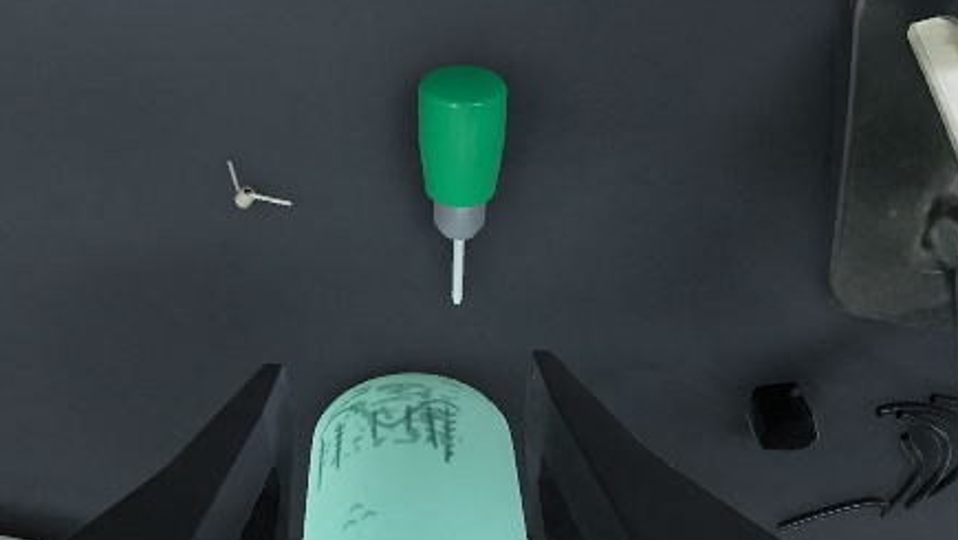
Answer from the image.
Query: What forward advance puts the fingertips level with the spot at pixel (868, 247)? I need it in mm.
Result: about 80 mm
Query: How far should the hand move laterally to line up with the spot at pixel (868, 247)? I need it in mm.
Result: right by 126 mm
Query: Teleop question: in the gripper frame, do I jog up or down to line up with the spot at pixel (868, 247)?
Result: down
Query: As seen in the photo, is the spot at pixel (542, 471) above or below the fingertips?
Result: below
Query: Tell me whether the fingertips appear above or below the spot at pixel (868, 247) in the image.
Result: below
